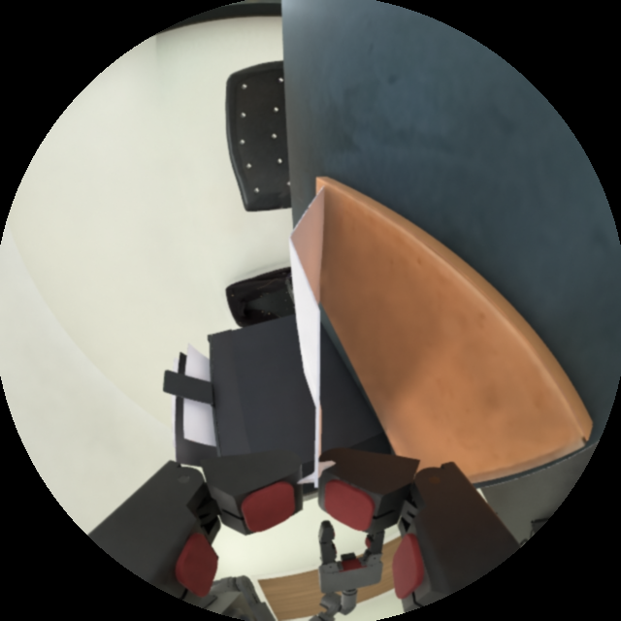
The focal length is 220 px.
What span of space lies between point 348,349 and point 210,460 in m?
0.258

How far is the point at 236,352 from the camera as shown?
1.434ft

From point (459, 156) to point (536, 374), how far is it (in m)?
0.130

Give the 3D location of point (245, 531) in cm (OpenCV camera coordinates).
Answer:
(-3.4, 11.5, 6.8)

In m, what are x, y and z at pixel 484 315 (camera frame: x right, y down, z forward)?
(0.097, 0.003, 0.095)

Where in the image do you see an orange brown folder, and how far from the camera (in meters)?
[505, 379], 0.084 meters

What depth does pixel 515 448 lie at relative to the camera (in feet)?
0.231

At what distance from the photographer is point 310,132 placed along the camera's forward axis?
0.879 feet

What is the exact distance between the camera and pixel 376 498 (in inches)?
2.77

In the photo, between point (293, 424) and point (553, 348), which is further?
point (293, 424)

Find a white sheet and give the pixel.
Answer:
(199, 427)

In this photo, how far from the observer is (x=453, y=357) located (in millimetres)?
125

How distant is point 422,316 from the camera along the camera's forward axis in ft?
0.494

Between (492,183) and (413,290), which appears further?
(413,290)

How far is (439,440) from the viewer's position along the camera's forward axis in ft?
0.482

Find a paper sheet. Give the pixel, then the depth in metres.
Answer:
(305, 260), 0.215 metres

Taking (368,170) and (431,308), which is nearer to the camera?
(431,308)

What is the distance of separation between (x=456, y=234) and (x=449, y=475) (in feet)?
0.465

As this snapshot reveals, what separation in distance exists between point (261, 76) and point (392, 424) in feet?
2.686

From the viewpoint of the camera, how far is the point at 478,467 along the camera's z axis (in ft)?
0.323
